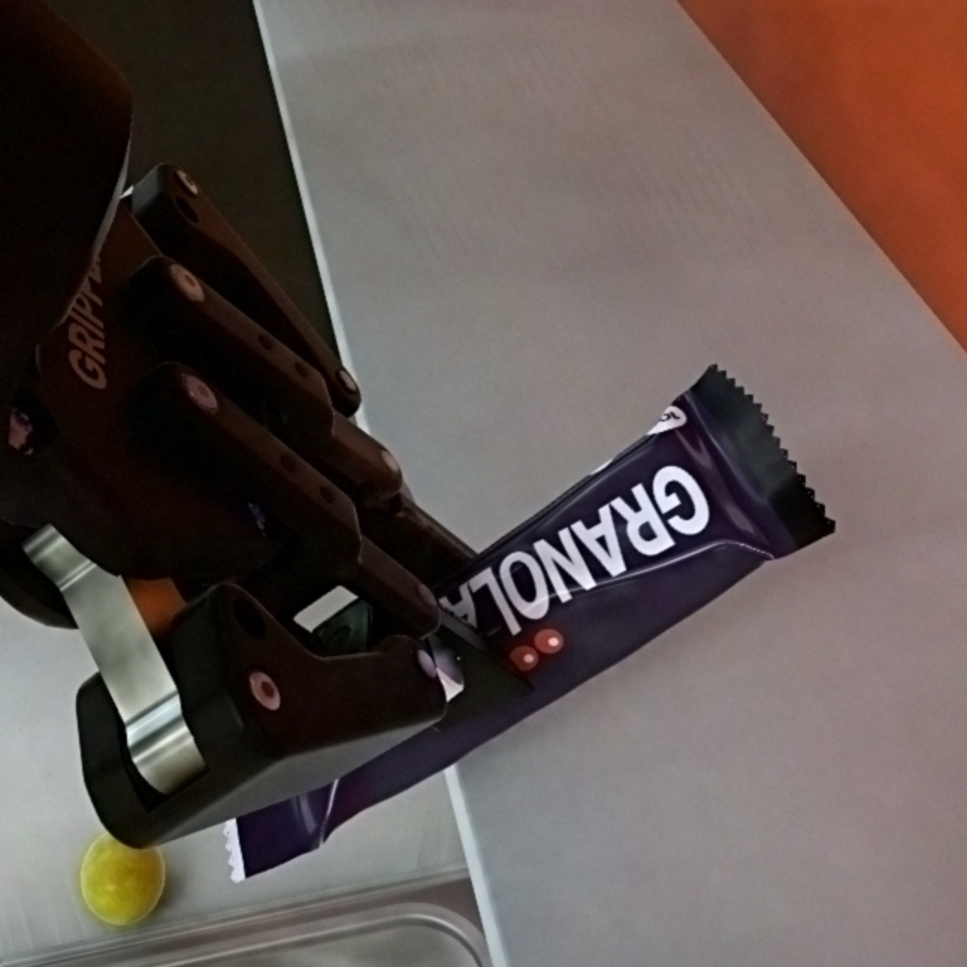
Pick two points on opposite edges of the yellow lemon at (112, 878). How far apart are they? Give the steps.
Real size ≈ 5.6 cm
Edge pixels: (82, 870), (161, 892)
Size in pixels = √((161 - 82)² + (892 - 870)²) = 82 px
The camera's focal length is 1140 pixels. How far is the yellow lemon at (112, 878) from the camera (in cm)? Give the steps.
Distance = focal length × real size / size in pixels = 1140 × 5.6 / 82 = 77.9 cm
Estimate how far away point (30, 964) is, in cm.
79.5
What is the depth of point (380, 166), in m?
0.471
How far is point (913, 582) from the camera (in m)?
0.314
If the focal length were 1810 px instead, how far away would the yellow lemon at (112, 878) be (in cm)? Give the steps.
Distance = focal length × real size / size in pixels = 1810 × 5.6 / 82 = 123.6 cm
